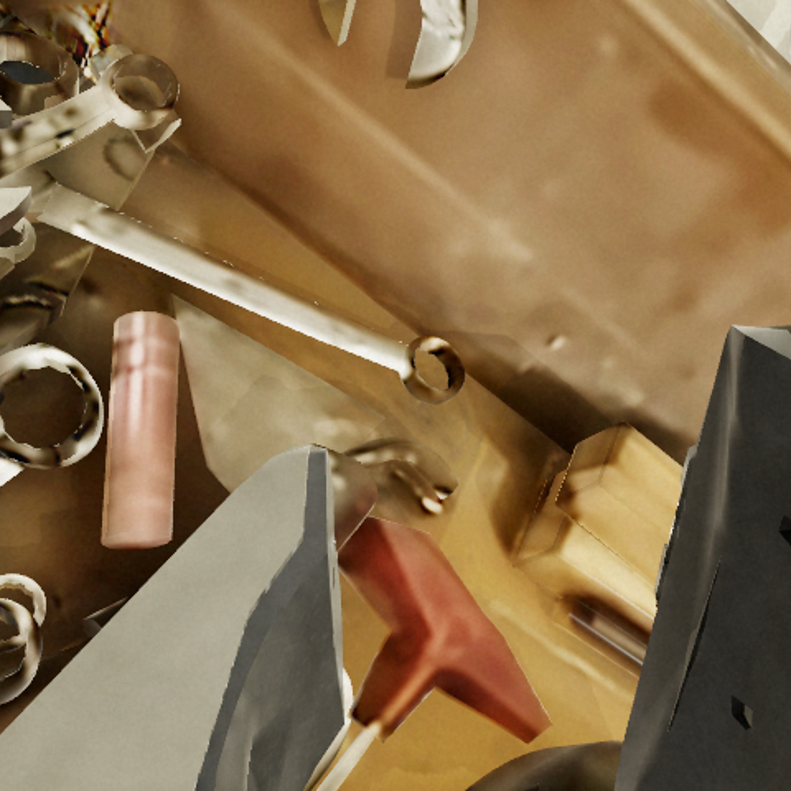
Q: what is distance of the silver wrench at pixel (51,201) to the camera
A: 25.2 centimeters from the camera.
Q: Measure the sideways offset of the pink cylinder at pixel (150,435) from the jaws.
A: 8.3 centimeters to the left, approximately.
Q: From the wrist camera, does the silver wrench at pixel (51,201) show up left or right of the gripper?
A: Left for the silver wrench at pixel (51,201).
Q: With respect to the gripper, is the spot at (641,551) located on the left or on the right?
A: Right.
